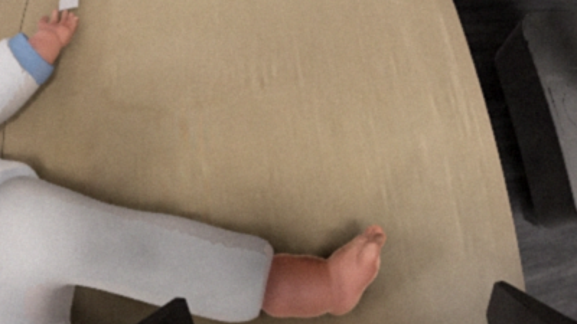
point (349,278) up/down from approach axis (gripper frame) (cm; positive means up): -6.7
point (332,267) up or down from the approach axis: down
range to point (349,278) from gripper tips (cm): 11.6
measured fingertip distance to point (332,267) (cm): 12.2
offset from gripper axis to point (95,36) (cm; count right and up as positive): [-20.9, 6.3]
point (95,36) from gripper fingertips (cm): 32.2
